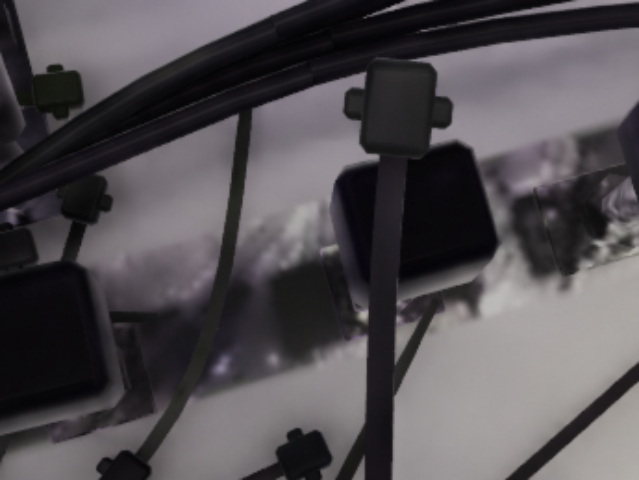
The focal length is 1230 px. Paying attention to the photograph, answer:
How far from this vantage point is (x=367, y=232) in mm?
178

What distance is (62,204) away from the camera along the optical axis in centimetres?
24.1

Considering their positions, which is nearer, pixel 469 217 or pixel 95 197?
pixel 469 217

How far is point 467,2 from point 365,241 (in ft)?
0.13

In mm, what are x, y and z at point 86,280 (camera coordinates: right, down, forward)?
(-33, 6, 176)

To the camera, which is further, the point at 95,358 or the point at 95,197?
the point at 95,197

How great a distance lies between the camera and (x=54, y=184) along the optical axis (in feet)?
0.61

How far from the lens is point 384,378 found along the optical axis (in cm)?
12.7

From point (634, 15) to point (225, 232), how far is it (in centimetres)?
9.4

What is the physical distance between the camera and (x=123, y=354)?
0.24 m

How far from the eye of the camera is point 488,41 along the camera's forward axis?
0.618 feet

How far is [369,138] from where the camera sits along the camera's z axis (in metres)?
0.12

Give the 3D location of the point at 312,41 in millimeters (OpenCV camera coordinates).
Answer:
(-1, -30, 187)

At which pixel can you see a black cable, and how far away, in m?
(338, 45), 0.187 m

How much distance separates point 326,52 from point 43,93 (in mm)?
79

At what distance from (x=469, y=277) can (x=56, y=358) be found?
2.50 inches

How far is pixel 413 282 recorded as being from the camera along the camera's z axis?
181 millimetres

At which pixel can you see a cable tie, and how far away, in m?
(50, 88), 0.244 m
